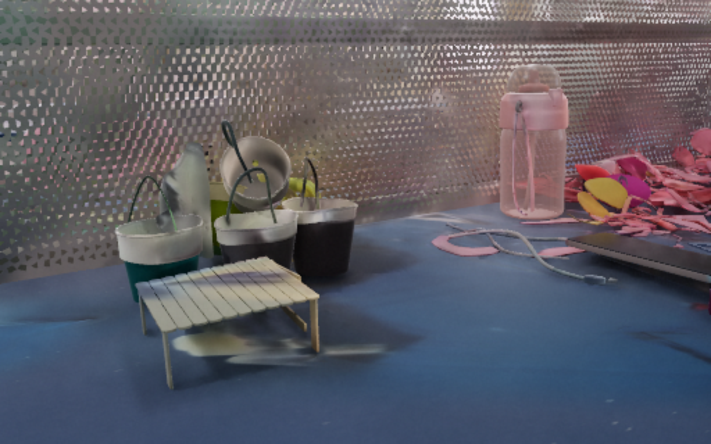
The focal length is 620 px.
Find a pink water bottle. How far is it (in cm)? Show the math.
Position in the image: (551, 171)
Edge pixels: (499, 174), (565, 174)
Span in pixels = 565 − 499 = 66 px
Physical span ≈ 8.3 cm
Depth = focal length × physical span ÷ span in pixels = 620 × 8.3 ÷ 66 = 78.0 cm
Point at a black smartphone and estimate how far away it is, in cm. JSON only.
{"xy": [614, 242], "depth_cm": 62.6}
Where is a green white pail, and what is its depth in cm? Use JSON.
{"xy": [163, 257], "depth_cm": 51.3}
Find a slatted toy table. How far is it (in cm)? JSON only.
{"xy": [199, 303], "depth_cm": 43.6}
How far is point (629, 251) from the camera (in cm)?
58.7
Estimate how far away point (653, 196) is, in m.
0.910
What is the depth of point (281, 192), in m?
0.600
